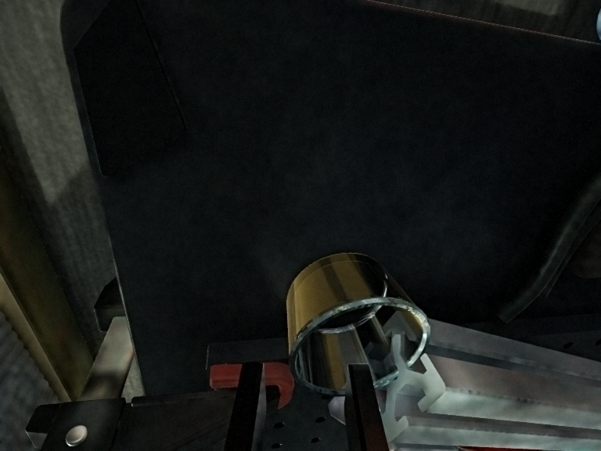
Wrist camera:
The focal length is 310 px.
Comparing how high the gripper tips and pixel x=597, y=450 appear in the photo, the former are higher.
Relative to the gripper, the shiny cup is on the right.
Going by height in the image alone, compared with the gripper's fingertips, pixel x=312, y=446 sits lower.
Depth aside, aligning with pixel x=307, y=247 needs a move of 0 cm to the right and 3 cm up.
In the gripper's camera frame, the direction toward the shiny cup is up.
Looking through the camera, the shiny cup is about 11 cm away.
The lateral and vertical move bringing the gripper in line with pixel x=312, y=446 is 1 cm to the right and 12 cm down.
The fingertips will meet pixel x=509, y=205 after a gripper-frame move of 9 cm to the right, 4 cm up and 6 cm forward.
